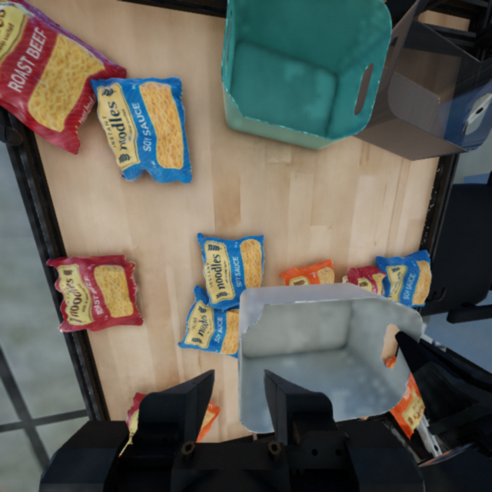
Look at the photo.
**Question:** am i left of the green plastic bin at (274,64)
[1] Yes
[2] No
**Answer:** 1

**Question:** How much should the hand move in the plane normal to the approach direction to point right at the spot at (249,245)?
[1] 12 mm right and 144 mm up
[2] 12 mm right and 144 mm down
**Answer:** 1

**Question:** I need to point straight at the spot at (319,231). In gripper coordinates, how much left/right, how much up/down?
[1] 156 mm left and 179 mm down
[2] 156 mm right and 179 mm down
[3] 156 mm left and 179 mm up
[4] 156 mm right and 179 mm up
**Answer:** 4

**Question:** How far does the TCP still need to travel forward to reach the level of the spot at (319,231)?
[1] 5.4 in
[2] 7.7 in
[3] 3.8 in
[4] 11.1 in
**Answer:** 1

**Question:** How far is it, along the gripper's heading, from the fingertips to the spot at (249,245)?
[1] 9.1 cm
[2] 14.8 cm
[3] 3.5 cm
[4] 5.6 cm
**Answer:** 1

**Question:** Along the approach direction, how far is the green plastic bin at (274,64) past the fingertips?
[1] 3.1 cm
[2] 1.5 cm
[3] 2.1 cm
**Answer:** 1

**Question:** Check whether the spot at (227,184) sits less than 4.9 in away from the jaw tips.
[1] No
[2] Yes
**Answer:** 1

